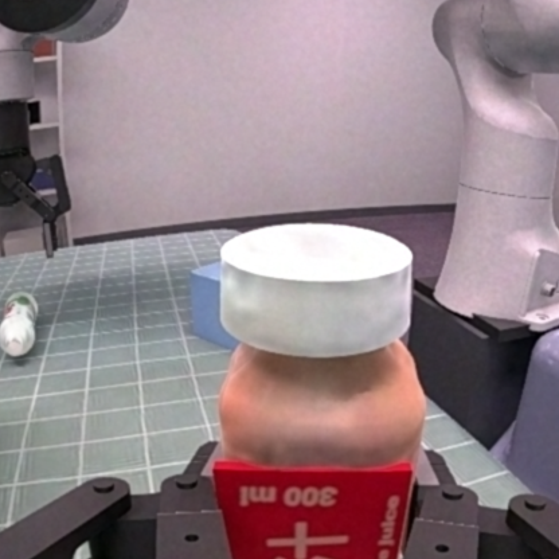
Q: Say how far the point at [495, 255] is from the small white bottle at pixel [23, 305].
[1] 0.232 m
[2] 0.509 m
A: 2
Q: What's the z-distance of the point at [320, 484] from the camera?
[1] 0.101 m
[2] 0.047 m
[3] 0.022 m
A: 1
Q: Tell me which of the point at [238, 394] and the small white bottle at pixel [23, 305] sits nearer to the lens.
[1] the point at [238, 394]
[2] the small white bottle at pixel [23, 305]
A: 1
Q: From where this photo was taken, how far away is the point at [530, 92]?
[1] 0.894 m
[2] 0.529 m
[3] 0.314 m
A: 2
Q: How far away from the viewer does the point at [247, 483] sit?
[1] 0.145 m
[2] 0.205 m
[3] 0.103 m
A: 3
